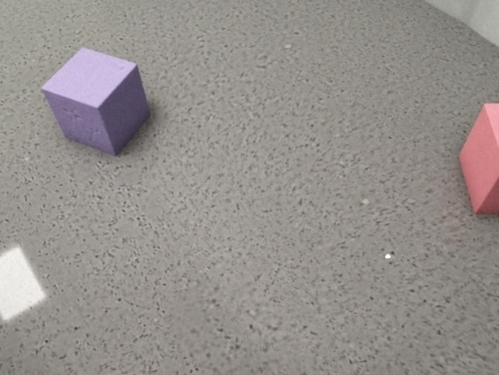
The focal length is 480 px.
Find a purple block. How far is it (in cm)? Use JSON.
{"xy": [81, 88], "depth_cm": 35.4}
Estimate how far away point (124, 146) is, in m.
0.392
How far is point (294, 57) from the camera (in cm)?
44.9
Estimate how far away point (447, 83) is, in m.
0.423
